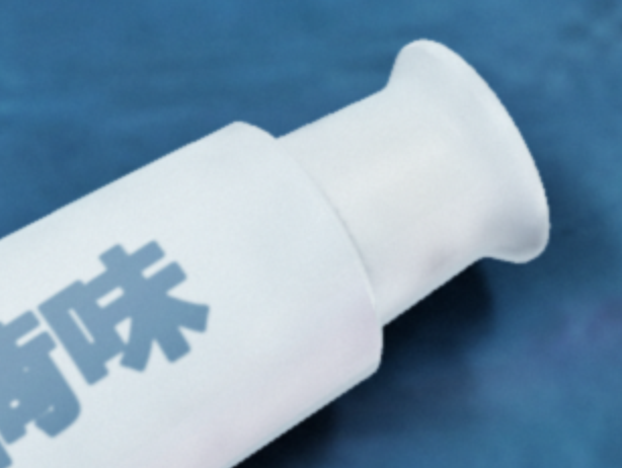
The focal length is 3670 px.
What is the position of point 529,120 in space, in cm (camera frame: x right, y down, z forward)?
(2.7, -1.4, 45.9)

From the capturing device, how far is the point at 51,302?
41.2cm

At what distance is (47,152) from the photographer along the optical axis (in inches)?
17.84

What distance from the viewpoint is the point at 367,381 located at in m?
0.440

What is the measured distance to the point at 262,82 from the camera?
46.0 centimetres

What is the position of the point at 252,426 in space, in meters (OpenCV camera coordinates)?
(-0.007, 0.022, 0.415)

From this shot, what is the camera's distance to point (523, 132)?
45.8 cm

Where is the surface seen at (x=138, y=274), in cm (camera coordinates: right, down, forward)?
(-1.9, 0.5, 41.2)

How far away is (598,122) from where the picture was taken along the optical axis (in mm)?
459

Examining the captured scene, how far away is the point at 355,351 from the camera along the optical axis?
0.418 meters

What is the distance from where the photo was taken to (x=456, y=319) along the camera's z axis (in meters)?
0.445

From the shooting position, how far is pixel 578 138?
45.8 centimetres
